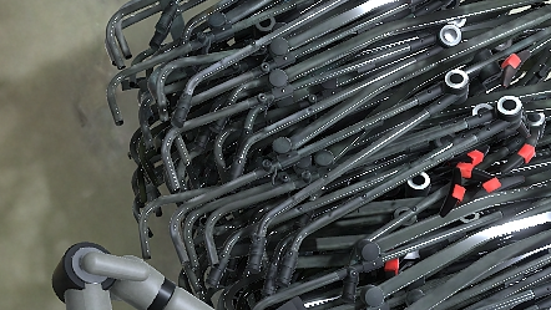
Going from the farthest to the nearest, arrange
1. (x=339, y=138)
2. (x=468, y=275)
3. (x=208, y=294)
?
(x=208, y=294) > (x=339, y=138) > (x=468, y=275)

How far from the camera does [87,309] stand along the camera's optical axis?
1214 mm

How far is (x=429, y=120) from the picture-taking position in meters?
1.836

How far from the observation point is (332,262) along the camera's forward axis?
181.1 cm

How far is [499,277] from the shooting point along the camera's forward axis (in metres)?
1.670

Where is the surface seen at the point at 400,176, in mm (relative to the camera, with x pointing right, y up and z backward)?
(254, -43, -1718)

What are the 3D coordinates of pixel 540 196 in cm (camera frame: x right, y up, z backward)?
(54.6, -8.6, -176.0)

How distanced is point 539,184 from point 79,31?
167.7cm

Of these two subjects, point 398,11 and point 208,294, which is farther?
point 208,294

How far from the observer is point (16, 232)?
8.732ft

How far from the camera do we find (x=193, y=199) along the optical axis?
1723 mm

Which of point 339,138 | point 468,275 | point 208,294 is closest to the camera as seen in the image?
point 468,275

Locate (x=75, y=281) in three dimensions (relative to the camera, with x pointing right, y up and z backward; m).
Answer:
(-0.298, -0.189, -1.229)

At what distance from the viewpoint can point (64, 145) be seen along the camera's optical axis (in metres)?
2.727

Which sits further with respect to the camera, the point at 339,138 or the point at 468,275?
the point at 339,138

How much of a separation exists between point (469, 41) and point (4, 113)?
63.54 inches

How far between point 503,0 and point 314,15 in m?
0.412

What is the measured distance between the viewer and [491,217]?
1.766m

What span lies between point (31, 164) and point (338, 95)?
1.307m

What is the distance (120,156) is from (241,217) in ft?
3.160

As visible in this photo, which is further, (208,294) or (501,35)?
(208,294)

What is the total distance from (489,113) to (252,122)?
0.491 m

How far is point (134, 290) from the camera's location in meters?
1.282
